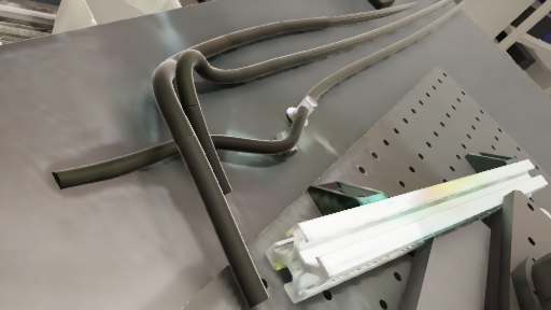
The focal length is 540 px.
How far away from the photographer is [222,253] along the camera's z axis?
23.9 centimetres

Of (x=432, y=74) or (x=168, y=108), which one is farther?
(x=432, y=74)

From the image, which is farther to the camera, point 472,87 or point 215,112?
point 472,87

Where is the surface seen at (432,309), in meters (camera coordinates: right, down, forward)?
(0.075, 0.074, 0.256)

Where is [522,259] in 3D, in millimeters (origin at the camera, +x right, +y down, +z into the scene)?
(136, 58, 296)

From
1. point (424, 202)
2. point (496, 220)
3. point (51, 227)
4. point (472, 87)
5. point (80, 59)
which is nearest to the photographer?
point (51, 227)

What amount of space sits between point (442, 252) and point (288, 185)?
3.61 inches

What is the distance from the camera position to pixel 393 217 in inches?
11.02

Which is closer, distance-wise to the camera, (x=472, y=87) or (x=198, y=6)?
(x=198, y=6)

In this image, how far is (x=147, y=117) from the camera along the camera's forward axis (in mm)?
265

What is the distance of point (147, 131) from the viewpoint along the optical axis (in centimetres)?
25.9

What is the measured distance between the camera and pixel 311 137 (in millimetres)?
342

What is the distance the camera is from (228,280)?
0.21 meters

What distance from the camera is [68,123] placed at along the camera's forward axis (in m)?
0.23

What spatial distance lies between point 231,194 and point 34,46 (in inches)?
4.54

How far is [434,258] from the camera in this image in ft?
0.93

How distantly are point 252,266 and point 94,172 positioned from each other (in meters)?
0.08

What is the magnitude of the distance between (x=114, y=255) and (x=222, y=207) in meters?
0.04

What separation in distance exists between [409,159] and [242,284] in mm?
203

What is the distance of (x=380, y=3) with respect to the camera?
0.57m

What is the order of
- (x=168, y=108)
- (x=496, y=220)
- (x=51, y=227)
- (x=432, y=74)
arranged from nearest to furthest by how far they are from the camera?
(x=51, y=227) → (x=168, y=108) → (x=496, y=220) → (x=432, y=74)

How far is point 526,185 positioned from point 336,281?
0.23 metres

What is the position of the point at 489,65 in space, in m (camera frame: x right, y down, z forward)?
(0.283, -0.119, 0.712)
